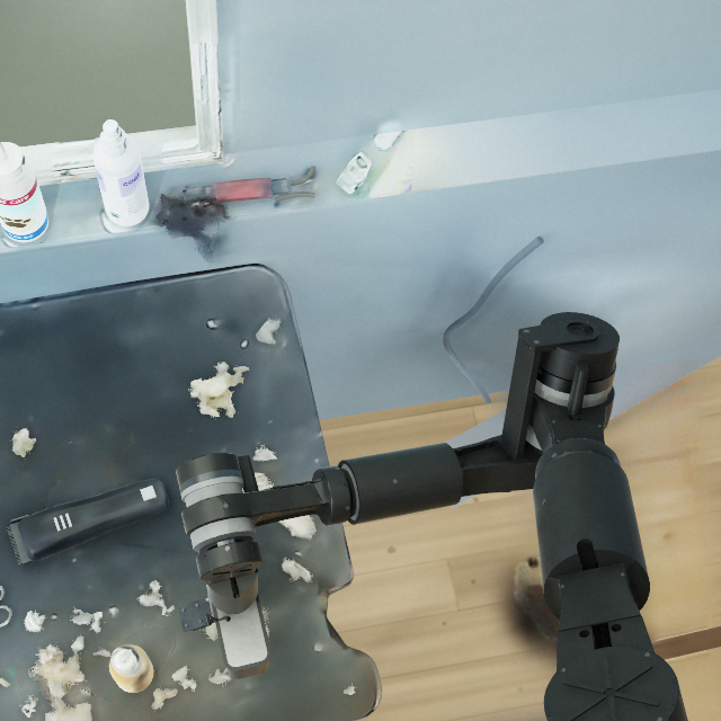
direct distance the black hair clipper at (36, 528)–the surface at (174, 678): 22 cm
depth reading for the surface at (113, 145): 133 cm
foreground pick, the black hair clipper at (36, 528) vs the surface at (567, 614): The surface at (567, 614)
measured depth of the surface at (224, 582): 118 cm
